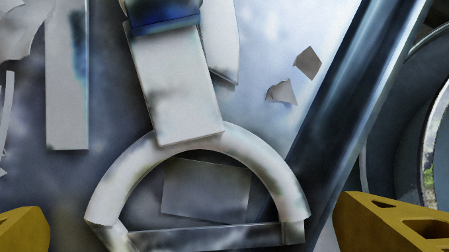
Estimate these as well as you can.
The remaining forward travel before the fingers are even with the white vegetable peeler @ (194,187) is 0.2 inches.
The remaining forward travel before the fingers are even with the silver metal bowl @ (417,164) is 2.7 inches.
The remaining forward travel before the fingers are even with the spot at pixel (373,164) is 4.3 inches.
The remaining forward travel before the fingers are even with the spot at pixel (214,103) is 0.4 inches.
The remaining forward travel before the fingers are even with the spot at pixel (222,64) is 1.1 inches.
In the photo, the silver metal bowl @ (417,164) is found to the right of the gripper.
